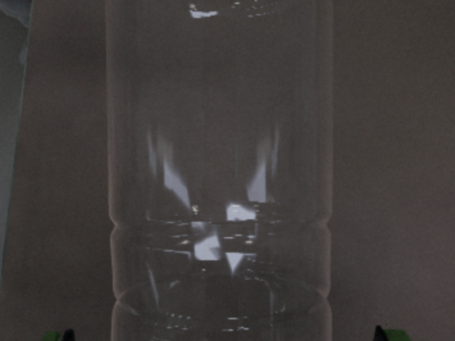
For the fingertips to be even with the surface at (46, 51), the arm must advance 2.9 in.
The surface at (86, 187) is positioned to the gripper's left.
The axial distance from the jaws to the surface at (86, 187) is 2.2 in.
Centering the tool tip on the surface at (46, 51) calls for a sideways translation of 2.9 in to the left.
The up/down offset of the surface at (46, 51) from the tool axis, in the gripper's own frame, is 3.2 in up.
